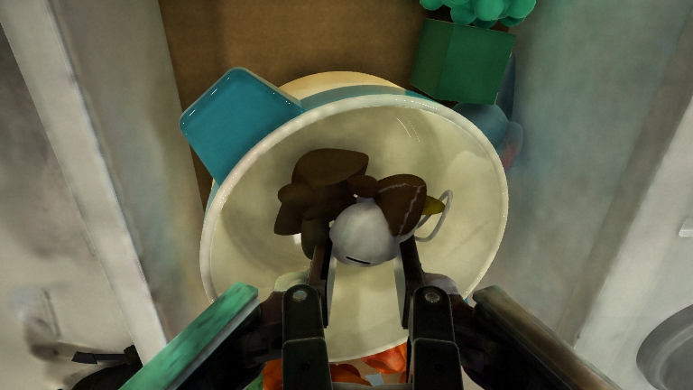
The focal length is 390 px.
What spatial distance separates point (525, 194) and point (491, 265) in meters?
0.055

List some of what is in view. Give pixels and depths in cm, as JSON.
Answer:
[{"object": "green block", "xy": [471, 51], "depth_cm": 15.6}]

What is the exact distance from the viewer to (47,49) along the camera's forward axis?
88mm

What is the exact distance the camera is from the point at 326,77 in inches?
6.10

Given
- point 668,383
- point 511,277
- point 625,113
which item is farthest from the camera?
point 511,277

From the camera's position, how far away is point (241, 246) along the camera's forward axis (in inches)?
7.58

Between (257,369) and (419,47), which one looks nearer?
(257,369)

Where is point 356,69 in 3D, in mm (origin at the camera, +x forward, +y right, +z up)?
(178, 5, 57)

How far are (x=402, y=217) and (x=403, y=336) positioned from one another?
70 millimetres

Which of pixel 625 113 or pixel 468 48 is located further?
pixel 468 48

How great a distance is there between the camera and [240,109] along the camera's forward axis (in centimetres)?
11.5

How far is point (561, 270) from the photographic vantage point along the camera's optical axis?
5.90 inches

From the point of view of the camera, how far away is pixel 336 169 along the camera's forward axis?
0.516 feet

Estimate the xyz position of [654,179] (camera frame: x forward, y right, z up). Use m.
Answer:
(0.106, 0.084, 0.004)

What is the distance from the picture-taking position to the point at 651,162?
0.349 feet

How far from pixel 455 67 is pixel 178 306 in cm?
14.6

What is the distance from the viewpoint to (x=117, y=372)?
3.022 ft

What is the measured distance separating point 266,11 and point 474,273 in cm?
14.4
